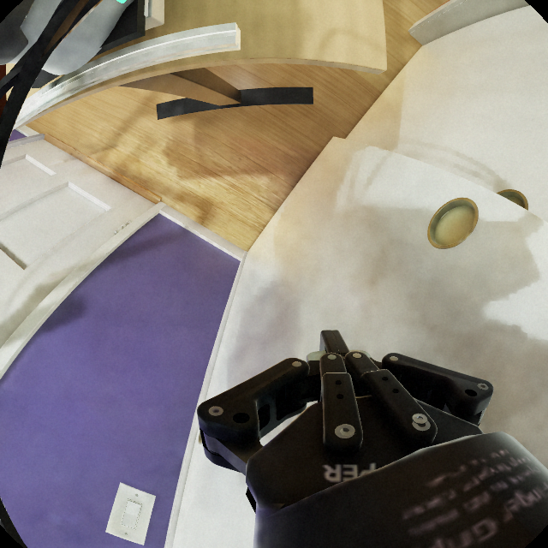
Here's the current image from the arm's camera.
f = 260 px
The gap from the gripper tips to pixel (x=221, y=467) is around 13.0in.
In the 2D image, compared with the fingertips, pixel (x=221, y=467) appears lower.
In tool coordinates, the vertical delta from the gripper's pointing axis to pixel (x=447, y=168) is 7.2in up.
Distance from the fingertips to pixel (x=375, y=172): 14.4in.
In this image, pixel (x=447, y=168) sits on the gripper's right.
